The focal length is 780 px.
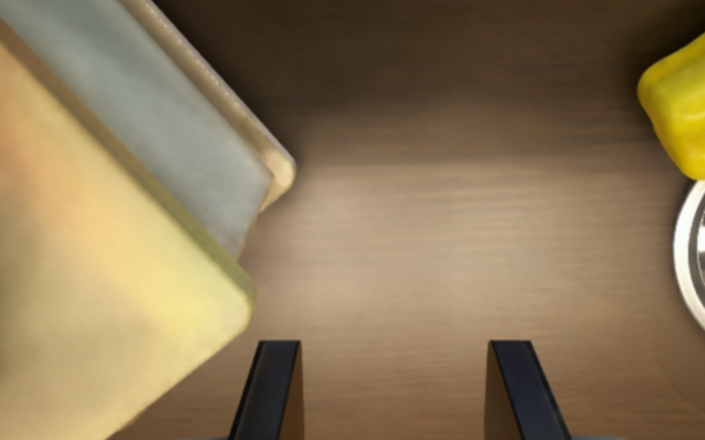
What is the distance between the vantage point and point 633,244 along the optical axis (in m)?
0.27

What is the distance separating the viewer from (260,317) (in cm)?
28.7

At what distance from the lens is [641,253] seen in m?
0.28

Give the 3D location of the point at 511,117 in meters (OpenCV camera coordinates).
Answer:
(0.054, -0.035, 0.261)

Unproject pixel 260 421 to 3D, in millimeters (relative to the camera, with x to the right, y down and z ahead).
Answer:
(-13, 29, 113)

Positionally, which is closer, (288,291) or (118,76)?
(118,76)

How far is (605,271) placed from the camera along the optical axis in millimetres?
278

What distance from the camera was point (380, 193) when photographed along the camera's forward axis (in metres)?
0.27

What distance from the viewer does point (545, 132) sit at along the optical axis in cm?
26.2

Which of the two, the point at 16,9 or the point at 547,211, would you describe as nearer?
the point at 16,9

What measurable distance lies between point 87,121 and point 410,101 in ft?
0.42

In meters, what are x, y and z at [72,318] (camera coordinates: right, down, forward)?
(-0.059, 0.021, 0.166)

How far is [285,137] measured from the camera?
0.872 feet

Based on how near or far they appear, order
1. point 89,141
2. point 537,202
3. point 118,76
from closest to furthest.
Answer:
point 89,141 → point 118,76 → point 537,202

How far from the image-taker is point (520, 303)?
28.3cm

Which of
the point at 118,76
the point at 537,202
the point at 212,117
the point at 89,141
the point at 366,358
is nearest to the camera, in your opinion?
the point at 89,141

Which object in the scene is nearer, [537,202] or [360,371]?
[537,202]

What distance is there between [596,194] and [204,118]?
0.445 feet

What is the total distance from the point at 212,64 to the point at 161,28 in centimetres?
2.1

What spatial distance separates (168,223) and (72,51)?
0.195 feet

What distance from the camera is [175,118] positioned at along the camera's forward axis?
0.22m

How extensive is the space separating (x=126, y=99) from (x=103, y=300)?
2.27 inches

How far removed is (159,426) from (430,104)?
0.528 feet
